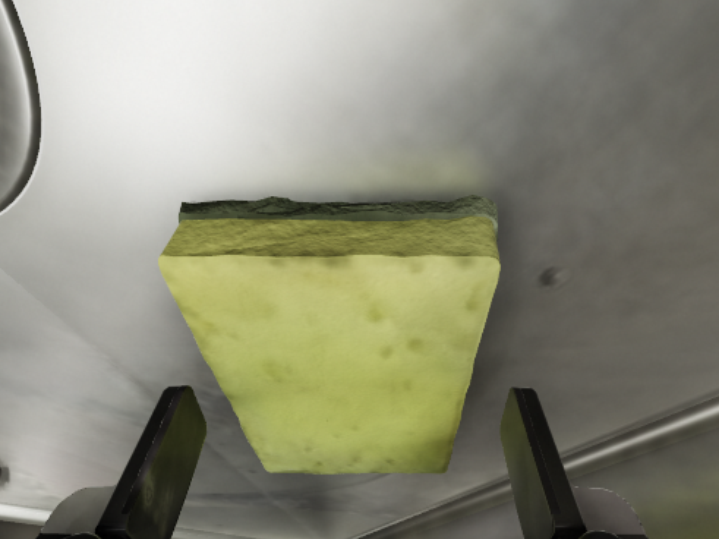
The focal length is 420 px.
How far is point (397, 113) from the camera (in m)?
0.079
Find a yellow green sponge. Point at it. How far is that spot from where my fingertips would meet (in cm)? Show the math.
Where the fingertips would meet: pixel (353, 372), depth ≈ 13.0 cm
Yellow green sponge: pixel (359, 344), depth ≈ 10.3 cm
Forward = object depth - fingertip depth = 10.3 - 13.0 = -2.7 cm
Right of the fingertips ≈ 0.3 cm
Down from the fingertips ≈ -1.1 cm
Straight-line distance = √(forward² + right² + down²) = √((-2.7)² + 0.3² + (-1.1)²) = 2.9 cm
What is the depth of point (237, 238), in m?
0.087
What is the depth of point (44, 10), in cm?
6.8
